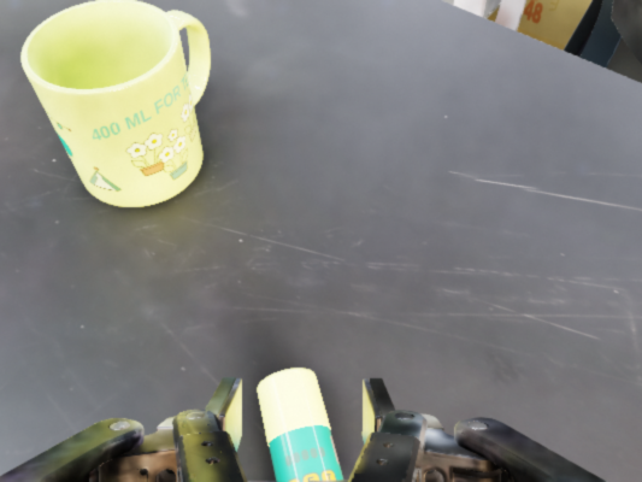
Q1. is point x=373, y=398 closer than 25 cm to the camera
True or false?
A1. True.

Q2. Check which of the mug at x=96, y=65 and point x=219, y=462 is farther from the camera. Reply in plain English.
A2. The farther one is the mug at x=96, y=65.

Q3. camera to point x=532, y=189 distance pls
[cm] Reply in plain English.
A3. It's 38.0 cm away.

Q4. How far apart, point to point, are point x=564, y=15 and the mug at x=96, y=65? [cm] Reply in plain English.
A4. 130.8 cm or so.

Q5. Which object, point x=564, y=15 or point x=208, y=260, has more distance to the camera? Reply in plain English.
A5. Point x=564, y=15 lies farther out.

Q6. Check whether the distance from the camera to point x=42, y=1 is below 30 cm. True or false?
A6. False.

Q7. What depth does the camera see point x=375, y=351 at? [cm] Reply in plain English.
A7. Roughly 31.1 cm from the viewpoint.

